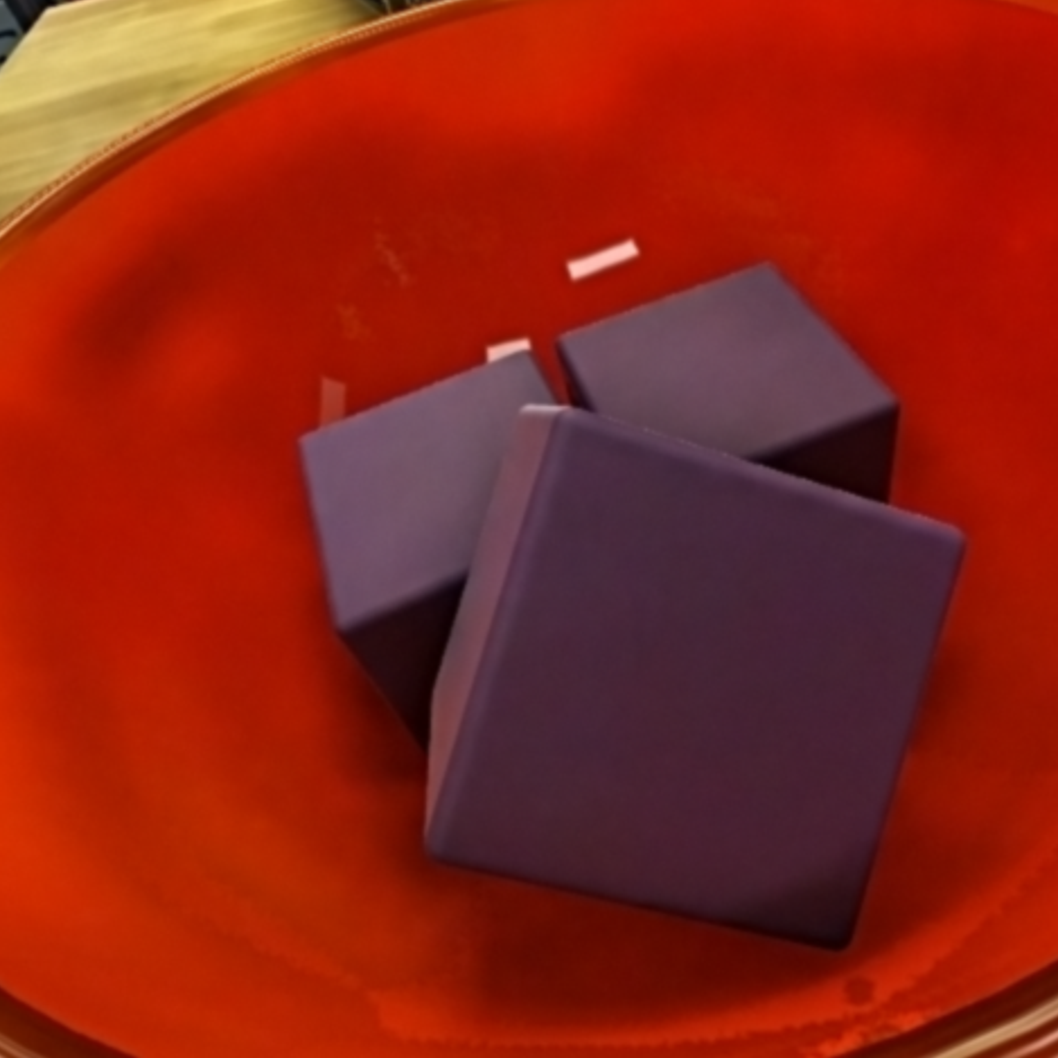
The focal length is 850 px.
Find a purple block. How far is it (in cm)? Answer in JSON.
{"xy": [711, 659], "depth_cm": 4.7}
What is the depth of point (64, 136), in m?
0.312
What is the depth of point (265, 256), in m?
0.102
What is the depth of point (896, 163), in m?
0.096
